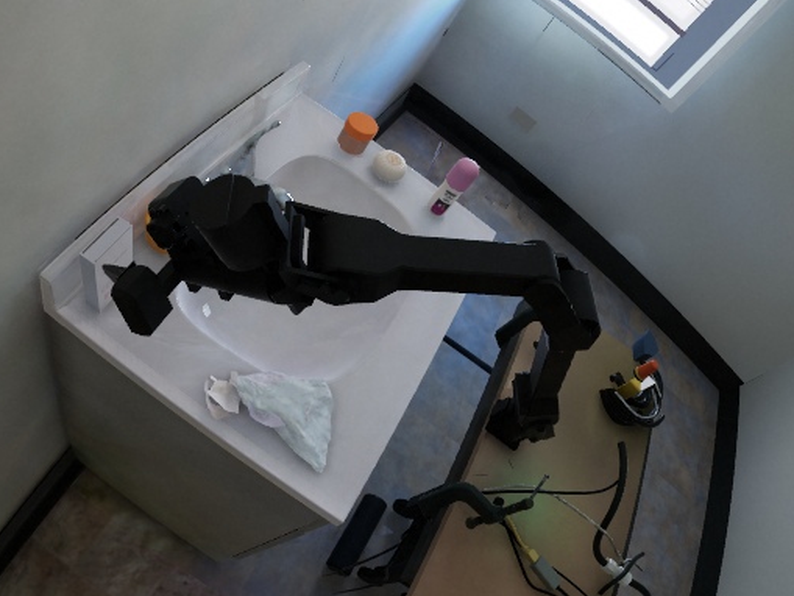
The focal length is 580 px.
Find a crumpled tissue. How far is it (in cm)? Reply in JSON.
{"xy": [312, 409], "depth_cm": 71.2}
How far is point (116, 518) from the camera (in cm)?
135.2
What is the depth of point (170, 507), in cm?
117.8
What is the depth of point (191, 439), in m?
0.761
